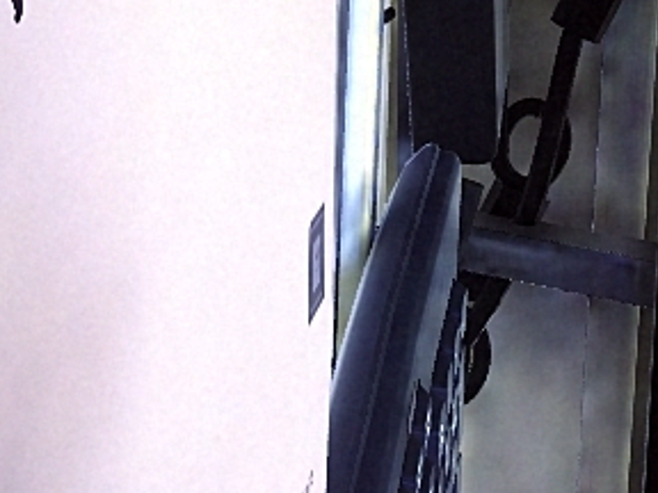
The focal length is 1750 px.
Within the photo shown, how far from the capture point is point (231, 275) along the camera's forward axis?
0.198m

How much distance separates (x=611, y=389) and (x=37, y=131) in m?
0.502

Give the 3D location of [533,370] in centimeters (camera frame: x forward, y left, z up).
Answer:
(60.7, -7.0, -4.3)

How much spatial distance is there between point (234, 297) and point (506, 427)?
0.422 m

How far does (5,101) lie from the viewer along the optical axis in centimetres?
11.1

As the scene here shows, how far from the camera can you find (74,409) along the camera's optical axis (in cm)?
13.3

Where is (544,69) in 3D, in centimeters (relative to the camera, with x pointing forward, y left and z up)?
(58.3, -7.1, 5.9)

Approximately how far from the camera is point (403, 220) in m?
0.436

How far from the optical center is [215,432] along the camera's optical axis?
194 mm

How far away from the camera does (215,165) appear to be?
0.184 metres

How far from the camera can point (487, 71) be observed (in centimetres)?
50.1

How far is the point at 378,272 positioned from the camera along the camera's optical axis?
0.416 m

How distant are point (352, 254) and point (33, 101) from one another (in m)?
0.325

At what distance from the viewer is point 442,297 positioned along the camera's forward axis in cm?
45.4

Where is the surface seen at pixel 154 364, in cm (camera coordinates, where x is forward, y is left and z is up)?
(16.1, 1.6, -1.1)
